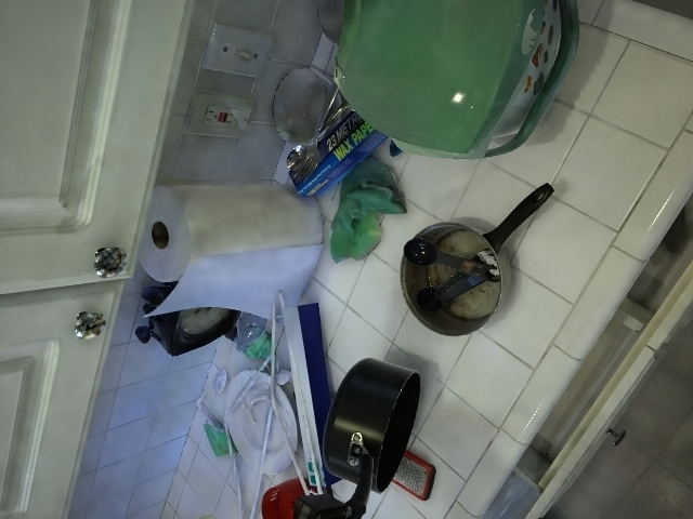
distance from camera to the kitchen foil box at (309,340) in centimetres?
Estimated at 104.8 centimetres.
Can you tell how far the green cloth at (358,225) is from the camera in centimetres?
Roughly 99.0 centimetres from the viewpoint.
Checking: how far is the black measuring spoons at (471,268) from my camera right now in centimetres?
It's roughly 83.8 centimetres from the lens.
